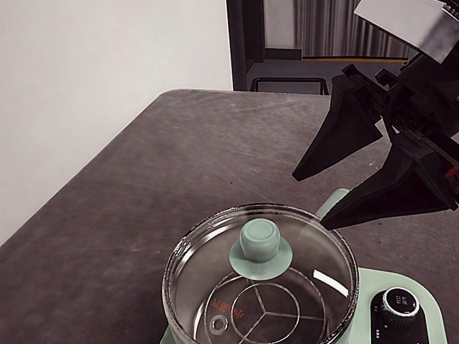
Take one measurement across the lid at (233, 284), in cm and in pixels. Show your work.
Physical size ~ 15.1 cm
Opposite edges: (163, 284), (359, 284)
Size in the image = 359 - 163 = 196 px
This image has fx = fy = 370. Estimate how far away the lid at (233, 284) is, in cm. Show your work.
Depth = focal length * physical size / size in the image = 370 * 15.1 / 196 = 28.5 cm
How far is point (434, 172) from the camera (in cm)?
20.9
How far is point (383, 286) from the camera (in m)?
0.388
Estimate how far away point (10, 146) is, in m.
0.538
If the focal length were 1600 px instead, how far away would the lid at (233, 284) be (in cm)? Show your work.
Depth = focal length * physical size / size in the image = 1600 * 15.1 / 196 = 123.3 cm
